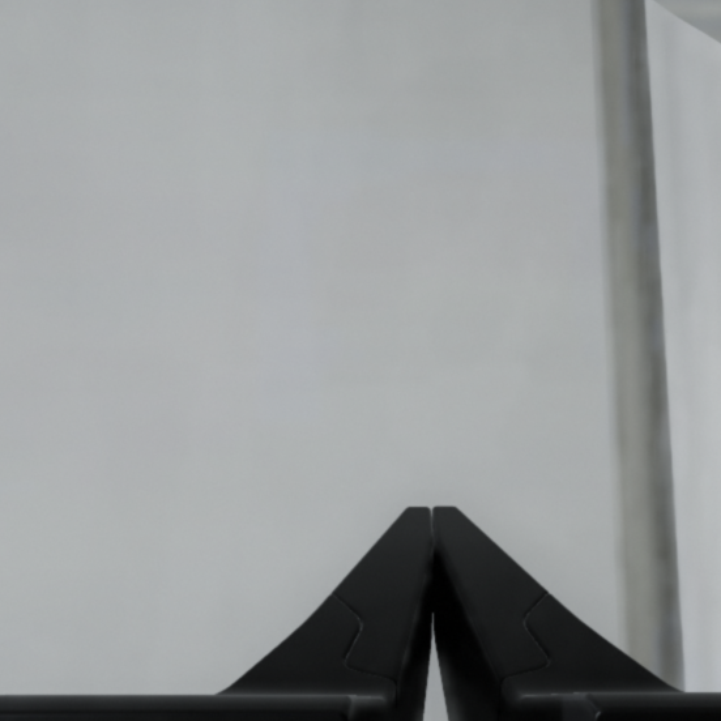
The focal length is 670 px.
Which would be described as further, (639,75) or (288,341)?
(639,75)

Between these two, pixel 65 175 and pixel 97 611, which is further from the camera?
pixel 65 175

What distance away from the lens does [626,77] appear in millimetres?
193

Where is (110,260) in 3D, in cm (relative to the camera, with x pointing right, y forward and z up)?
(-6.6, 18.3, 2.6)

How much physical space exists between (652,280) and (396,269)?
72mm

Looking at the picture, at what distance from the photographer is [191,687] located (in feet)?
0.52

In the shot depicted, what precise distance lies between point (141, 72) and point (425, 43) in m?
0.08

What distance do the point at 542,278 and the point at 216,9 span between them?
0.12m

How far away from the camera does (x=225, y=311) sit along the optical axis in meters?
0.18

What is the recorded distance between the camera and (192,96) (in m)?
0.19

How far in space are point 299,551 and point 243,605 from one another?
0.72 inches

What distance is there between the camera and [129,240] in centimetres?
18.4

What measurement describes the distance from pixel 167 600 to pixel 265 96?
0.445ft

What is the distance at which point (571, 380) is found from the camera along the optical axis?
16.9cm

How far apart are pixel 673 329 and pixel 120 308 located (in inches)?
5.83

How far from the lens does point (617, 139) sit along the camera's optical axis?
18.5cm

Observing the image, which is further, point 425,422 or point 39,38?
point 39,38

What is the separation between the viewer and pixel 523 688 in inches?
2.33

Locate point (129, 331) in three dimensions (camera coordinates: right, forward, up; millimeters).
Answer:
(-59, 179, 7)

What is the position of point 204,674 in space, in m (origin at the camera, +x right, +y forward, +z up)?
(-0.037, 0.160, -0.075)

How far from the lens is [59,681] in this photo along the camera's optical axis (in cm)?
16.2
